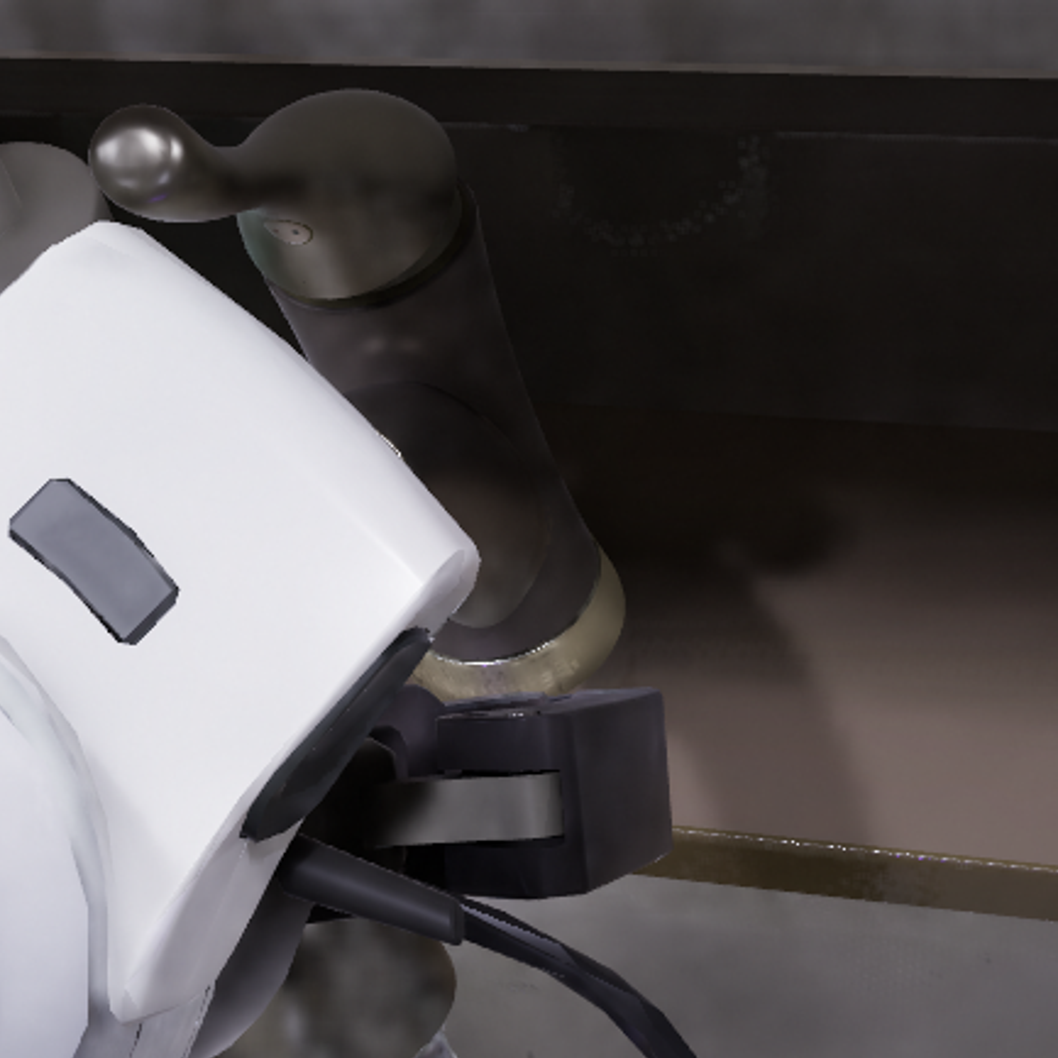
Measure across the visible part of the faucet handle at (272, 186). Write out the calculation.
True size ≈ 3.7 cm
Endpoints: (272, 115), (272, 280)
Size in pixels = 280 - 115 = 165 px
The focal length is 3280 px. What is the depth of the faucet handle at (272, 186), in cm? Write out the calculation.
Depth = focal length · true size / size in pixels = 3280 · 3.7 / 165 = 73.6 cm
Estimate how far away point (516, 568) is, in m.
0.78
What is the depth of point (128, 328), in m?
0.39
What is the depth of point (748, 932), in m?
0.84
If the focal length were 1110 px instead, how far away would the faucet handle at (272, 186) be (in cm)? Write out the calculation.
Depth = focal length · true size / size in pixels = 1110 · 3.7 / 165 = 24.9 cm
